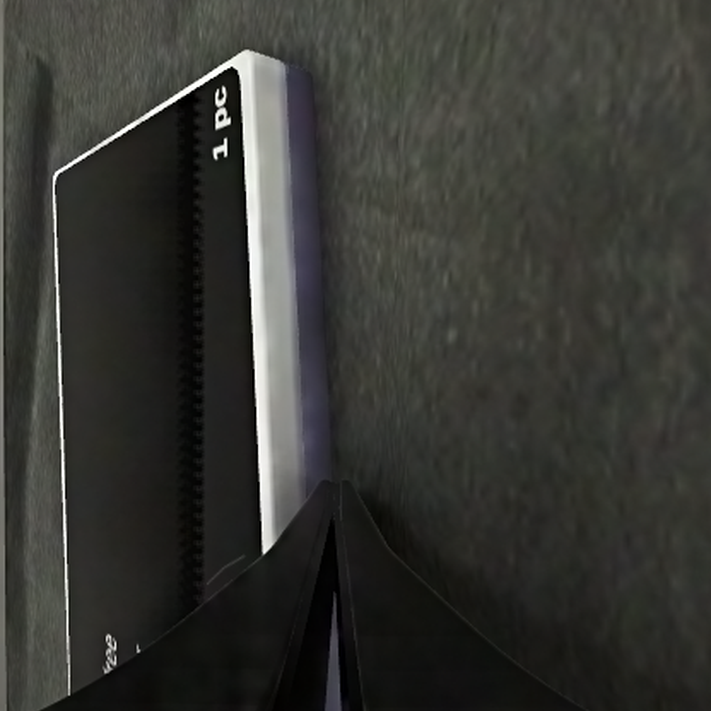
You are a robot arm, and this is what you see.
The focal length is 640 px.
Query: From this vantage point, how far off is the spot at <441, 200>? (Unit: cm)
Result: It's about 10.5 cm away.
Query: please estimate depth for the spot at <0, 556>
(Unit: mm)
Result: That's 288 mm.
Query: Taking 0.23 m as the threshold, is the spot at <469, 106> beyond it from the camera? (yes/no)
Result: no
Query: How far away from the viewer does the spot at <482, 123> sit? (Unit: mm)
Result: Around 99 mm.
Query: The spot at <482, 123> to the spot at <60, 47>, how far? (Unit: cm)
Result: Close to 19.3 cm.
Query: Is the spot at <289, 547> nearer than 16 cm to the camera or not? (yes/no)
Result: yes
